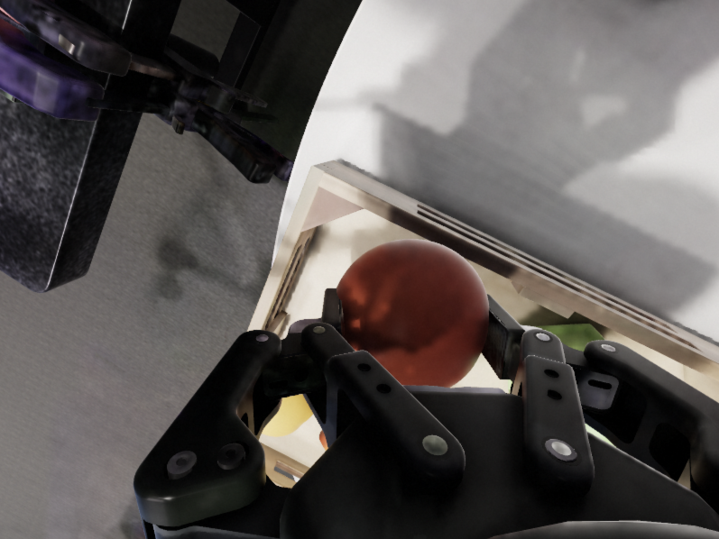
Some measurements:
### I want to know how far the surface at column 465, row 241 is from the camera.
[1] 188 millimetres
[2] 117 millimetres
[1]

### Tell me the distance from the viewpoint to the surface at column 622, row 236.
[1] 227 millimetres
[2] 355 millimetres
[1]

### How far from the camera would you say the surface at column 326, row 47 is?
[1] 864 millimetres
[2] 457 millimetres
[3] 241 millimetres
[1]

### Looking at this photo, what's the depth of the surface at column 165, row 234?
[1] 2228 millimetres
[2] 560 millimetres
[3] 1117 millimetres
[3]

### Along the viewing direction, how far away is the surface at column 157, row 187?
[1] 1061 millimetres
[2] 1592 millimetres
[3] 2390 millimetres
[1]

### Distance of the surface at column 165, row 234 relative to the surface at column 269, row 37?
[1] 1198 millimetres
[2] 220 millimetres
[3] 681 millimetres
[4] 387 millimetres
[3]

